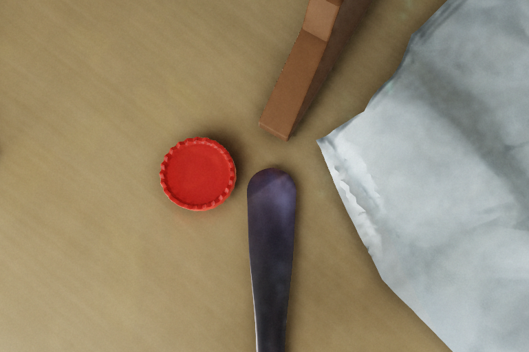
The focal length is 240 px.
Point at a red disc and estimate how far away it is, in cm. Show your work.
Pixel: (213, 177)
Edge pixels: (159, 173), (235, 173)
Size in the image = 235 − 159 = 76 px
True size ≈ 3.3 cm
Depth = focal length × true size / size in the image = 240 × 3.3 / 76 = 10.4 cm
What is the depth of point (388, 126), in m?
0.094
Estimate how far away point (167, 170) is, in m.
0.104
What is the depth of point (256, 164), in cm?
10.9
